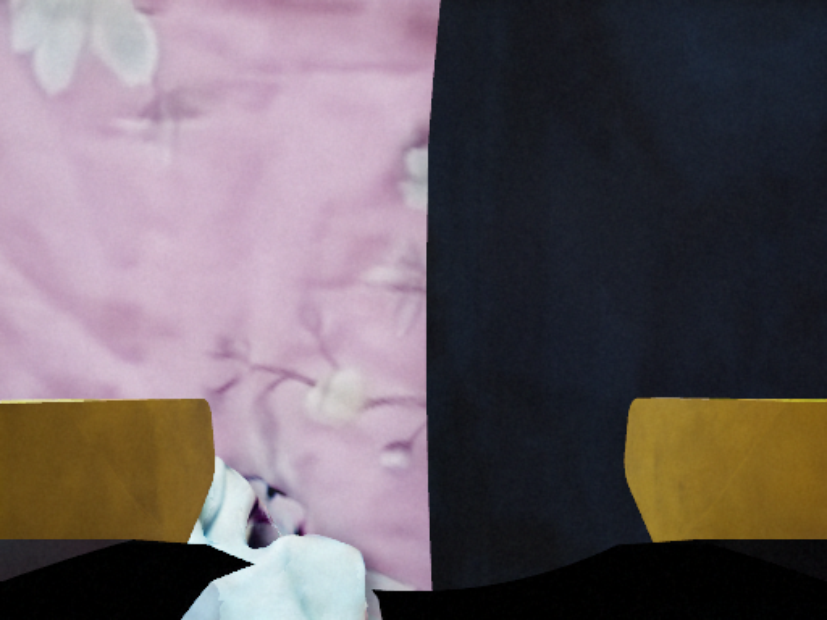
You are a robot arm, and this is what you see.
Measured along the approach axis, the fingertips are short of point (604, 123) by 5.6 cm.
The planar move that aligns the end effector with point (301, 270) is 4.7 cm to the left and 0.6 cm up.
The distance separating point (506, 121) from the fingertips is 8.2 cm.
